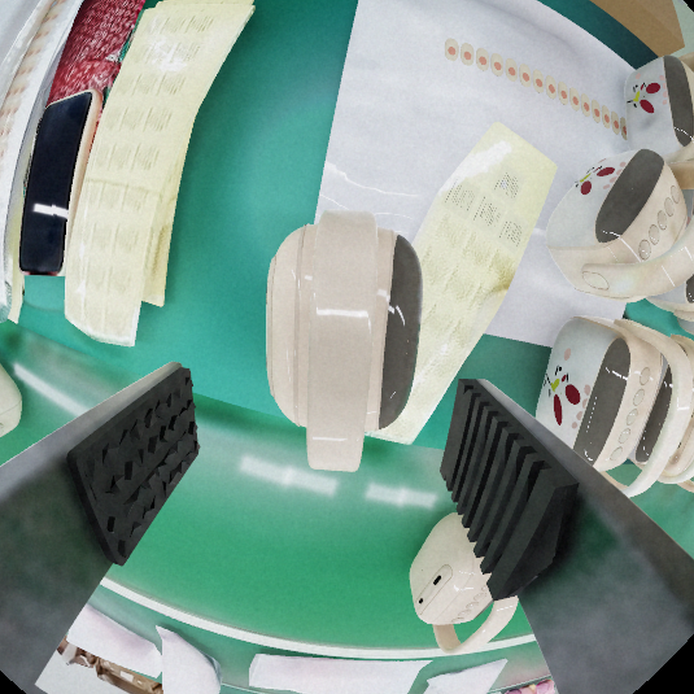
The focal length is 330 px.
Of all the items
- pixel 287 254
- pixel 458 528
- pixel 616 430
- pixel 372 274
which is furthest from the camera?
pixel 458 528

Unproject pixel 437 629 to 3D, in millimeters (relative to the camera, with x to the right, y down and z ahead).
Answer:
(87, 264, 221)

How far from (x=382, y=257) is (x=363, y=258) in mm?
37

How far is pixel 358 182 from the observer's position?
19.9 cm

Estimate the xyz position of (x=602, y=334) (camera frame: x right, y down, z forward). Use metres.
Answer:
(0.164, -0.005, 0.168)

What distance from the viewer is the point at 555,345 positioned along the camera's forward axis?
210 mm

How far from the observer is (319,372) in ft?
0.34

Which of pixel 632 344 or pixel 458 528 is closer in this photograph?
pixel 632 344

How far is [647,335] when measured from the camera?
14.1cm

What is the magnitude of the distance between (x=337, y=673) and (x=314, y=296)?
61.9cm

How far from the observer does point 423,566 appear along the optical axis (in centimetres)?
24.5

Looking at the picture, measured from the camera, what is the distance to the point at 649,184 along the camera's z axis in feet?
0.39

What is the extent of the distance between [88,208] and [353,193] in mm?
191

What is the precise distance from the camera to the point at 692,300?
148 millimetres

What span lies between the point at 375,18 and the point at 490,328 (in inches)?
10.09

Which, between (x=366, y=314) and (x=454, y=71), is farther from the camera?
(x=454, y=71)

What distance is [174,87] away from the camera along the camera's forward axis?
149mm
